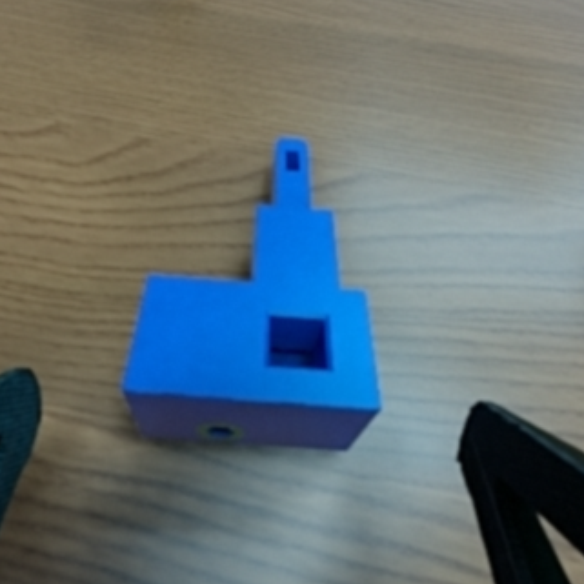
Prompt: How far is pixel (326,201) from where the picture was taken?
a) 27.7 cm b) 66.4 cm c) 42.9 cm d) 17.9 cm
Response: d

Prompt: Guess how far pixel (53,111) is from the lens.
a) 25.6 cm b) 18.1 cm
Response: b

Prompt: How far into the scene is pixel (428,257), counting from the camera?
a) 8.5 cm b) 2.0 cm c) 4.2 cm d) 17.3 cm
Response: d

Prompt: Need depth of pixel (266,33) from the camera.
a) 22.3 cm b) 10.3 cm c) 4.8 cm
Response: a

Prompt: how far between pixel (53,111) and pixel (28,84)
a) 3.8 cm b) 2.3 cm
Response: b

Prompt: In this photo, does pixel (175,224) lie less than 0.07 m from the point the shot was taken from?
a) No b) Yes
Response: a

